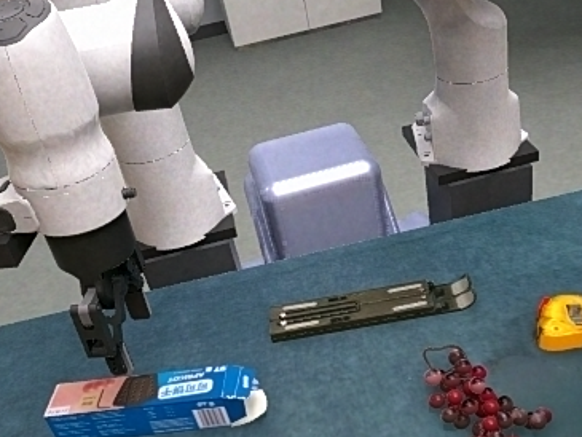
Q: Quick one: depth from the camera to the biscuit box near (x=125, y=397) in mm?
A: 765 mm
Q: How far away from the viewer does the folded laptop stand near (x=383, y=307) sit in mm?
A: 857 mm
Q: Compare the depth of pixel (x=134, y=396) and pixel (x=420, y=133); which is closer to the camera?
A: pixel (x=134, y=396)
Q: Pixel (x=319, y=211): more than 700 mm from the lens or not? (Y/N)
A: Y
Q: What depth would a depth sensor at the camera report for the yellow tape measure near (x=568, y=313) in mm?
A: 765 mm
